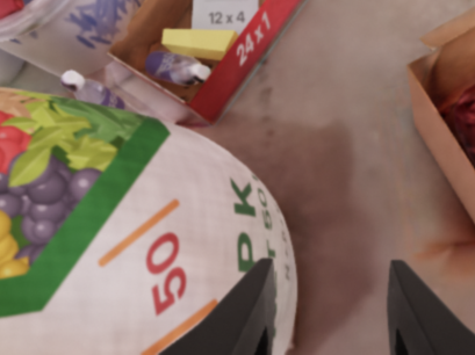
Determine the left-right offset of the surface at (37,239) from the fingertips. Use a full sentence.
To be in line with the surface at (37,239), the fingertips should slide 21.7 centimeters to the left.

Would you say the surface at (124,195) is left or right of the gripper? Use a full sentence.
The lateral correction needed for the surface at (124,195) is to the left.

if the hand moves 17 centimeters straight ahead, does it still fall short of the surface at (124,195)
Return a boolean.
True

